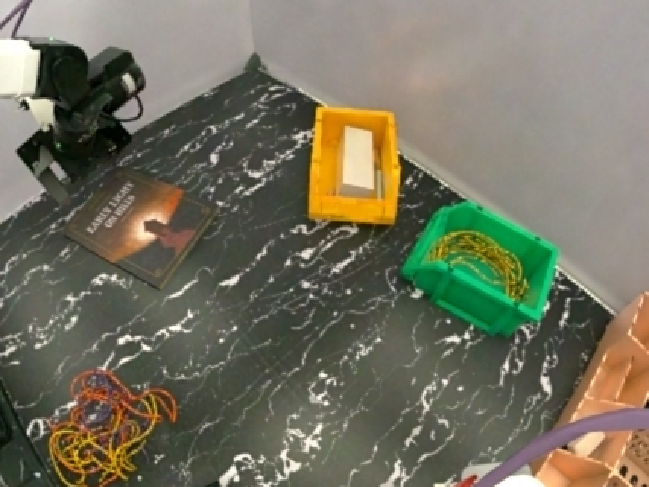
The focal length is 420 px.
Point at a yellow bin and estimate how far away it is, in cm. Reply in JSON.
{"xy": [333, 204], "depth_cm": 57.0}
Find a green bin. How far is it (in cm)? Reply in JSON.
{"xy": [496, 308], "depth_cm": 48.1}
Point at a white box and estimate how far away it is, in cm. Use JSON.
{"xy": [360, 143], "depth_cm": 62.5}
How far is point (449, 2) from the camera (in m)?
0.467
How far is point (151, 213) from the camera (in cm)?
60.3
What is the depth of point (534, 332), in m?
0.513
